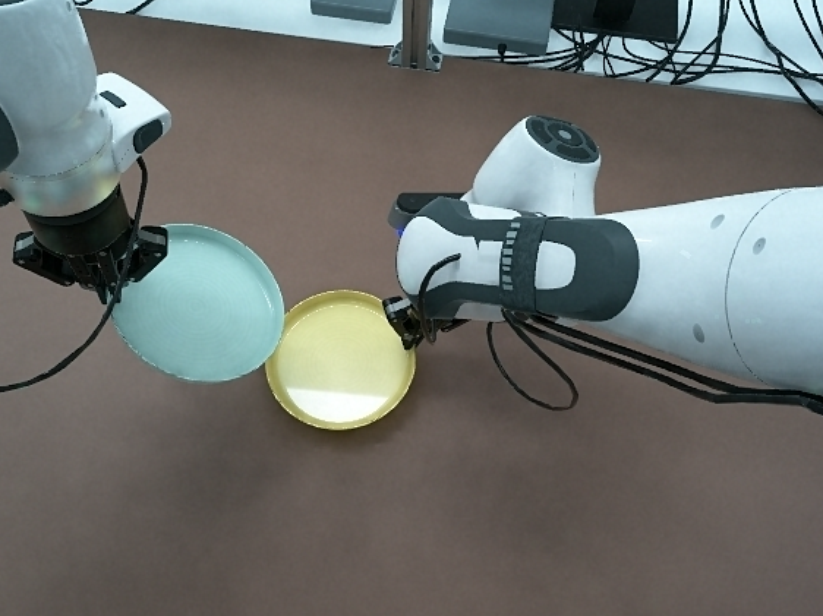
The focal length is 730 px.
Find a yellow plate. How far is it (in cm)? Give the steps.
Position in the image: (353, 357)
Edges: (297, 305), (378, 418)
Size in pixels = √((378 − 297)² + (418 − 305)²) = 139 px
Real size ≈ 17.9 cm
Distance from the camera = focal length × real size / size in pixels = 730 × 17.9 / 139 = 94.0 cm
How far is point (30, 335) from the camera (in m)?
0.958
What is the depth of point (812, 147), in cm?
107.4
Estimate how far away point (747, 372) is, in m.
0.387
